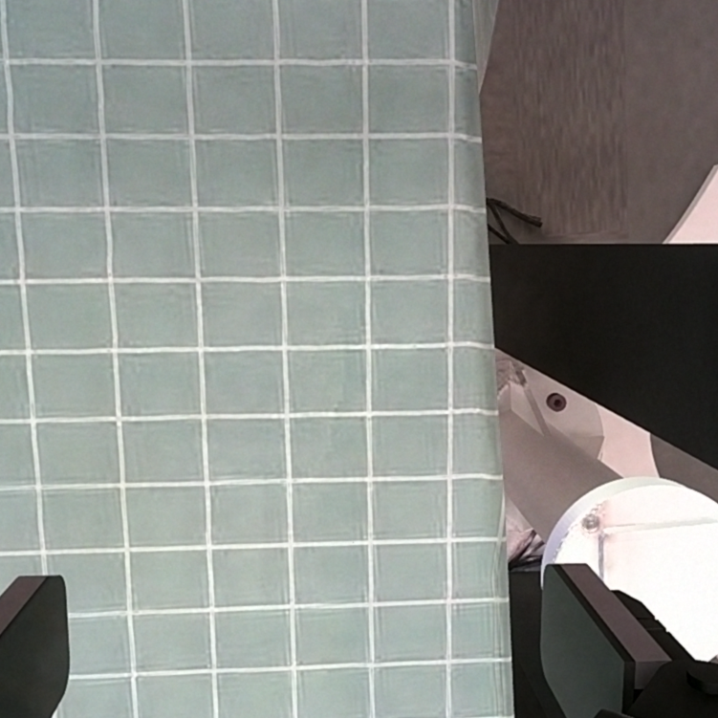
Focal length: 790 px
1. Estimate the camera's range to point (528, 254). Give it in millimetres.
Roughly 912 millimetres from the viewpoint.
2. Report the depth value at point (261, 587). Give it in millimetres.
Close to 458 millimetres.
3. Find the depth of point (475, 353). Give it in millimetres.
Depth: 446 millimetres.
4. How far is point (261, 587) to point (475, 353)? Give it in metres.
~0.184 metres
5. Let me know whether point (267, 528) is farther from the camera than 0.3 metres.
Yes
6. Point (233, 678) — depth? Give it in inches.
Somewhere near 18.3 inches.
